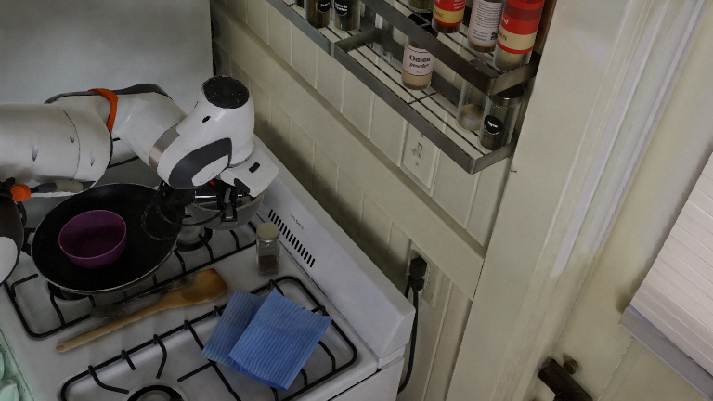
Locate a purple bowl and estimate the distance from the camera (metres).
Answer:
(104,246), 1.417 metres

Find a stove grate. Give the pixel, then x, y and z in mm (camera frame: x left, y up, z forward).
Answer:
[124,353], at (386, -254, 1262)

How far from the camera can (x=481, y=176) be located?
109.3 centimetres

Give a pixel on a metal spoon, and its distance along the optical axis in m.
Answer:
[103, 309], 1.349 m

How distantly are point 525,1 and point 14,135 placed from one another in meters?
0.568

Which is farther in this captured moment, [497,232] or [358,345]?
[358,345]

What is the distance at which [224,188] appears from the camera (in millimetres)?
1262

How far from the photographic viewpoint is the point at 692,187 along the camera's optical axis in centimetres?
93.7

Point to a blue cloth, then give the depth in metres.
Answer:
[275,356], 1.249 metres

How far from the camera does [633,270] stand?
42.21 inches

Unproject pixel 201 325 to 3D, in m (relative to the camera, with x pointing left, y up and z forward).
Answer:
(0.278, -0.225, 1.363)

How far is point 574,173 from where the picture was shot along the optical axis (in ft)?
3.010

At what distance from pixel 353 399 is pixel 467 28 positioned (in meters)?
0.692

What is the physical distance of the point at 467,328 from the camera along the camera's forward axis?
124.5 cm

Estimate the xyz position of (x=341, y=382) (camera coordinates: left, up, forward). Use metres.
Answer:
(0.026, -0.310, 1.288)

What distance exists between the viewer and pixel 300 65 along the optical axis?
141.9 centimetres

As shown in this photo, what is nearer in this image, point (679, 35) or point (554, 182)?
point (679, 35)

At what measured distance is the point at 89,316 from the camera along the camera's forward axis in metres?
1.344

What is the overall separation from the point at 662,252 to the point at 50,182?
29.97 inches

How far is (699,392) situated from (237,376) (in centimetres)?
72.9

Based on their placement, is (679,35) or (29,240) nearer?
(679,35)
